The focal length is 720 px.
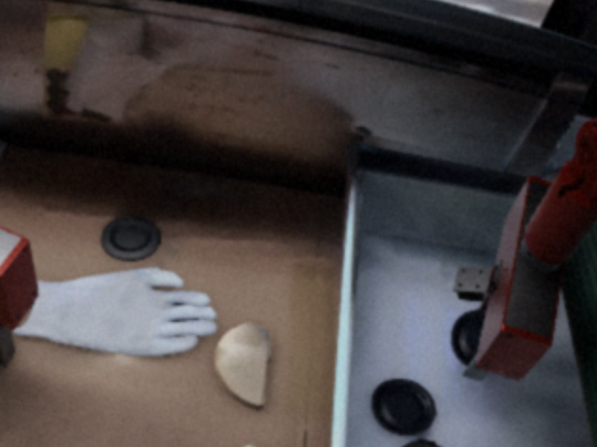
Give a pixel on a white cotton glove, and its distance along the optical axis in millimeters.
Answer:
(144, 319), 727 millimeters

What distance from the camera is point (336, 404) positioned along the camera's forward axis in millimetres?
573

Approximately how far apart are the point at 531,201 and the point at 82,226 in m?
0.489

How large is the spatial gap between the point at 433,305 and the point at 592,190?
0.357 meters

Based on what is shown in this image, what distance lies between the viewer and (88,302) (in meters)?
0.729

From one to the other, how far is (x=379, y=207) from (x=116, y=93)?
12.82 inches

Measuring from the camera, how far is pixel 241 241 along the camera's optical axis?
0.823m

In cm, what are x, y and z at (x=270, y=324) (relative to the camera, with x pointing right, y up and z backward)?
(-3.0, -10.6, -75.5)

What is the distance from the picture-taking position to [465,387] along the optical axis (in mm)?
737

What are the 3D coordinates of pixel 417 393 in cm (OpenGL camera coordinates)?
(12.2, -17.4, -72.0)

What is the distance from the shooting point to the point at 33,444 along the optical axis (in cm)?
62.6

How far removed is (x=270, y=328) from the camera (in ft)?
2.468

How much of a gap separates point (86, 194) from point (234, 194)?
0.178 meters

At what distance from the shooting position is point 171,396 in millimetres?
684

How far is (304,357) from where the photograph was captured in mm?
739
